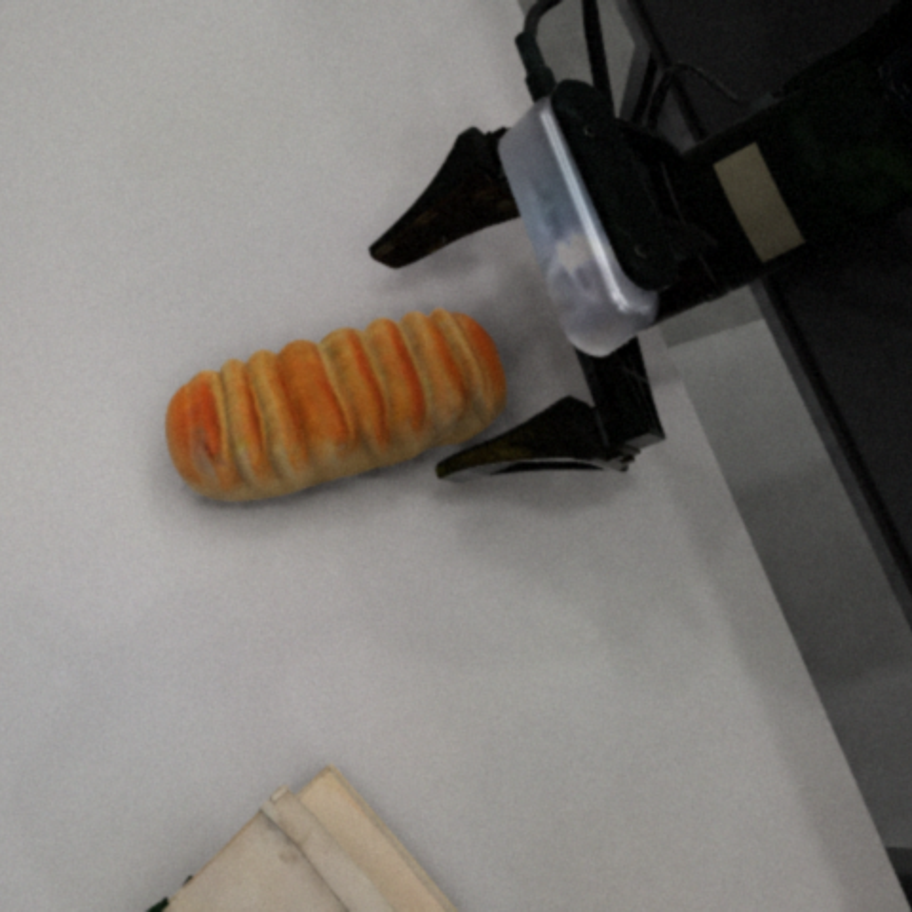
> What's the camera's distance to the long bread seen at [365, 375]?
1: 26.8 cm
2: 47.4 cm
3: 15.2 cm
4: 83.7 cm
2: 47.4 cm
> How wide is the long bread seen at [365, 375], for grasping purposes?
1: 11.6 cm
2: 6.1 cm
2: 6.1 cm
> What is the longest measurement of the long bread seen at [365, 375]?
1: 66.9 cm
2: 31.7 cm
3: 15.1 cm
3: 15.1 cm
